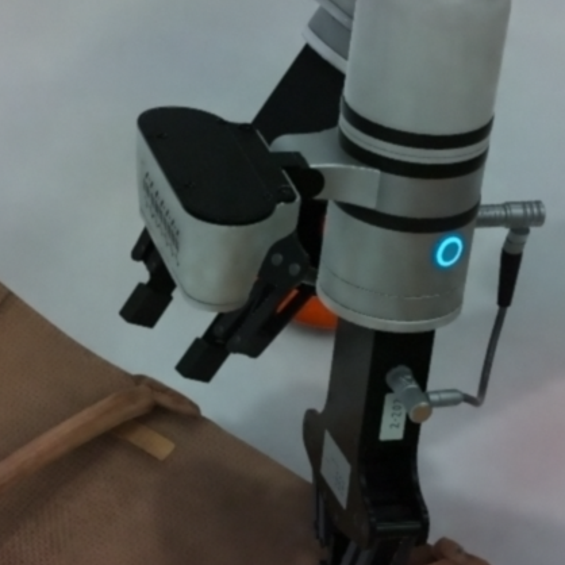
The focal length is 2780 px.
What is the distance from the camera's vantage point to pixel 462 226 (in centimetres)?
104.7

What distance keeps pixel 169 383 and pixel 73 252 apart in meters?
0.11

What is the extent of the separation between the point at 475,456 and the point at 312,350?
0.354 ft

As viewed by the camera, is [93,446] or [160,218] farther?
[93,446]

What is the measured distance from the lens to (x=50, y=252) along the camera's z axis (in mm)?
1473

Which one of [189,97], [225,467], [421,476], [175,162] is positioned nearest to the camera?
[175,162]

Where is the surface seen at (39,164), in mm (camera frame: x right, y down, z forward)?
(-134, -65, 1532)

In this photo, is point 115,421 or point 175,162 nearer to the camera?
point 175,162

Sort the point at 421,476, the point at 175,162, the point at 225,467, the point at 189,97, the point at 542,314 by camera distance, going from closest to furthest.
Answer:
the point at 175,162 → the point at 225,467 → the point at 421,476 → the point at 542,314 → the point at 189,97

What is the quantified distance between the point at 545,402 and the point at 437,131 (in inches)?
16.30

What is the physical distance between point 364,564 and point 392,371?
82 millimetres

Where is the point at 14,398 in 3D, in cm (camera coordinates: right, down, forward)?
(-12.0, 5.2, 124.6)

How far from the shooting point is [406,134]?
1.02m

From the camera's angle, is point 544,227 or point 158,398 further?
point 544,227

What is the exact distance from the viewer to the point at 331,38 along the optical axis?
116.1 cm

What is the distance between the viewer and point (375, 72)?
1.02m

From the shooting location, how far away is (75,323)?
4.689 ft

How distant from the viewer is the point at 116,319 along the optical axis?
4.706 ft

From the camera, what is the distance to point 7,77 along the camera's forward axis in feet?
5.22

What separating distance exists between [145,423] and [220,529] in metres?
0.07

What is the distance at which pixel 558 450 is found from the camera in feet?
4.54

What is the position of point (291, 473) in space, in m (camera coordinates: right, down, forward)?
(0.004, 0.084, 1.214)

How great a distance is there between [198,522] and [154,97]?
44.0cm
